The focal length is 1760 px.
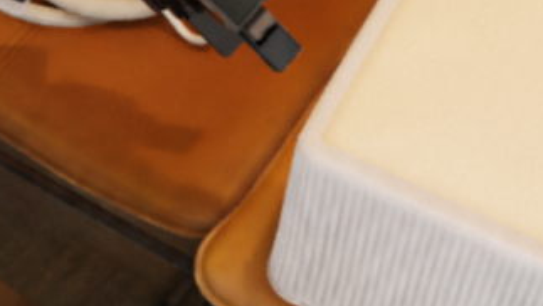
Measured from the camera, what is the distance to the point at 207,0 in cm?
99.5

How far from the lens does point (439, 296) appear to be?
1067 millimetres

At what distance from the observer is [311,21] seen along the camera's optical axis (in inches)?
50.66

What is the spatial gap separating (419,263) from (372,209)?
47 mm

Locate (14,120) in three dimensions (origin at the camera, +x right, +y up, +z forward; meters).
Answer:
(-0.187, 0.024, 1.275)

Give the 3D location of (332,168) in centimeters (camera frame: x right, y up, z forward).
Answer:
(3.5, -0.9, 102.5)

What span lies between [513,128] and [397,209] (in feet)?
0.289

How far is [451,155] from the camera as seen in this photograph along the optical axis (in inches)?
40.69

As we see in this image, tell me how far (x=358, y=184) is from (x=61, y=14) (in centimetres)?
37.6

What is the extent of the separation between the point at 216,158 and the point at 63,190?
155 mm

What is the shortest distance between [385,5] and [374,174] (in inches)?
4.87

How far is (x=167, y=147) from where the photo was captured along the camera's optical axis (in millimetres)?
1238

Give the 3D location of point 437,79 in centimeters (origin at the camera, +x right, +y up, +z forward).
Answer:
(10.0, 4.4, 106.3)

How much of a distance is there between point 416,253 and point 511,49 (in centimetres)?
14.0

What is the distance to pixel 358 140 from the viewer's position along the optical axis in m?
1.036

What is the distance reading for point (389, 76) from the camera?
1062 mm

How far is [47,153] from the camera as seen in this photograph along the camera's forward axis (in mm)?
1264

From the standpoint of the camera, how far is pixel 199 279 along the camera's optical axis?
1177mm
